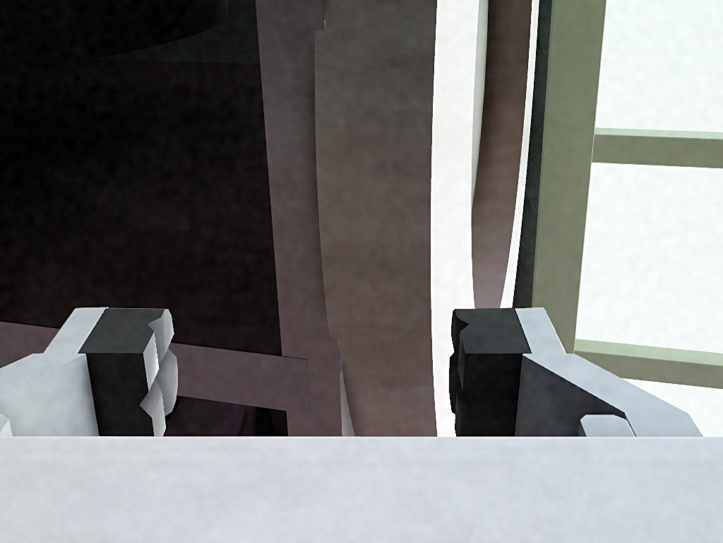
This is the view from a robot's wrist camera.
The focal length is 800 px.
| the surface at column 61, row 21 depth | 0.279 m |
| range the surface at column 68, row 170 to the surface at column 210, row 519 | 0.351 m |
| the surface at column 68, row 170 rearward offset from the surface at column 479, row 449 | 0.309 m |
| range the surface at column 330, row 73 to the surface at column 61, row 21 | 0.141 m |
| nearest to cam (the surface at column 210, row 519|the surface at column 414, row 36) | The surface at column 210, row 519 |
